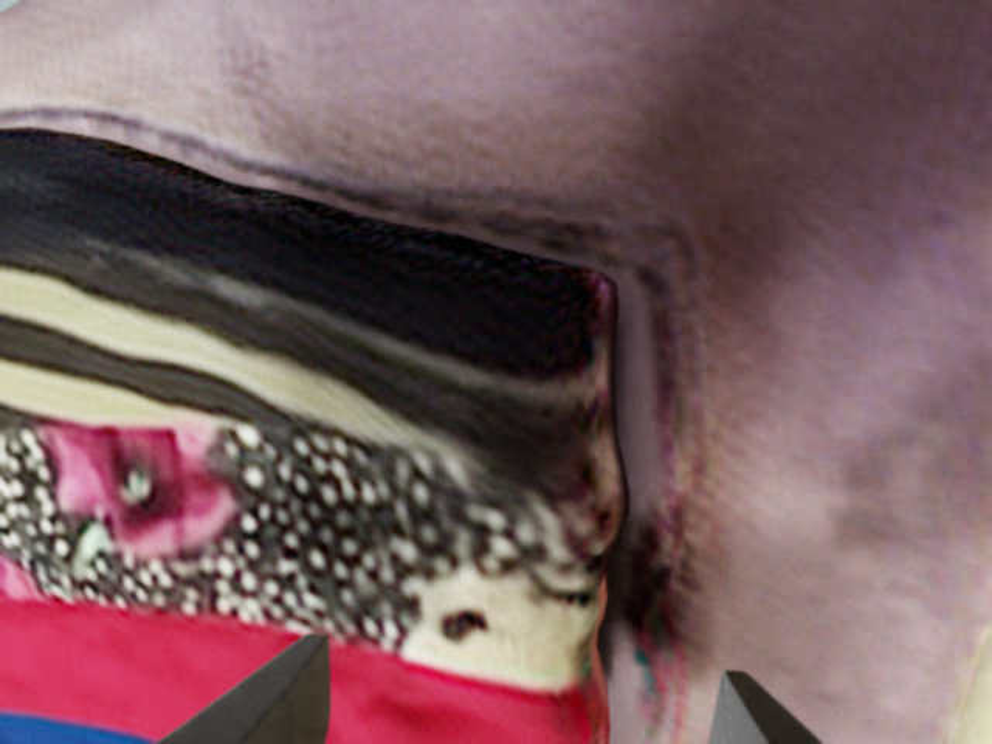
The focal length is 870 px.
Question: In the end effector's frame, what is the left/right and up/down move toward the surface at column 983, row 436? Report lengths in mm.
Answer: Right: 57 mm, then up: 32 mm.

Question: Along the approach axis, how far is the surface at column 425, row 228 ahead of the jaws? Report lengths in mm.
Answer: 43 mm.

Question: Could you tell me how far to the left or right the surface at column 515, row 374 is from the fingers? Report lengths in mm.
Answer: Left: 2 mm.

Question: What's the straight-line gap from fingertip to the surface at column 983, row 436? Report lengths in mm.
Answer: 67 mm.

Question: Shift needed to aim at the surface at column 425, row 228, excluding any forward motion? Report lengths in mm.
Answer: Left: 17 mm, then up: 50 mm.

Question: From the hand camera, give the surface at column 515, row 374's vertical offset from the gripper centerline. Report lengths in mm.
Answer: Up: 37 mm.

